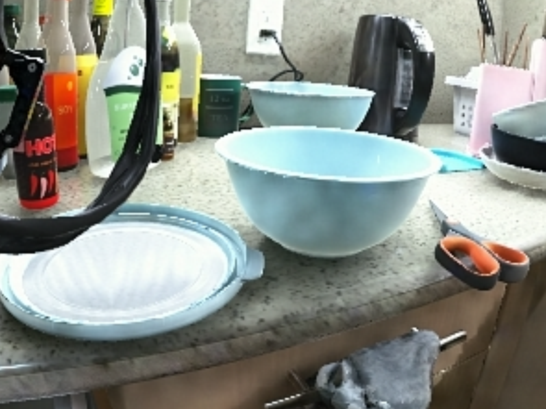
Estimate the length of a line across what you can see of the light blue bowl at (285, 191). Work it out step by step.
True span ~ 13.8 cm
Edge pixels: (235, 192), (421, 192)
Span in the image = 421 - 235 = 186 px
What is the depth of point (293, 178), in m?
0.29
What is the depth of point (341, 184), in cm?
28.5
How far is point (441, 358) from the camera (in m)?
0.45
